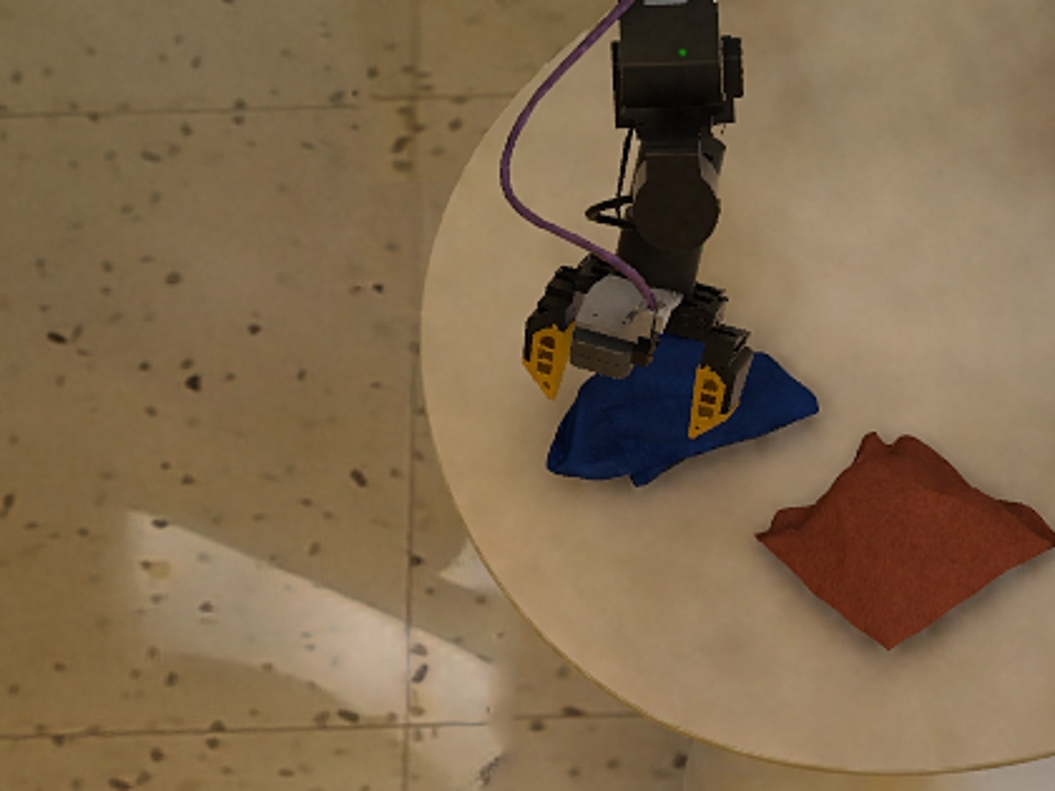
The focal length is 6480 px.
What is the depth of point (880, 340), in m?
4.52
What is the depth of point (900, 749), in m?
4.34
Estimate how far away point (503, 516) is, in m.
4.45
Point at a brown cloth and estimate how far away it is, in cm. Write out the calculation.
Pixel: (885, 511)
Endpoints: (842, 472), (968, 597)
Span in pixels = √((968 − 842)² + (597 − 472)²) = 177 px
Actual span ≈ 12.2 cm
Depth = focal length × actual span / span in pixels = 6480 × 12.2 / 177 = 446.6 cm
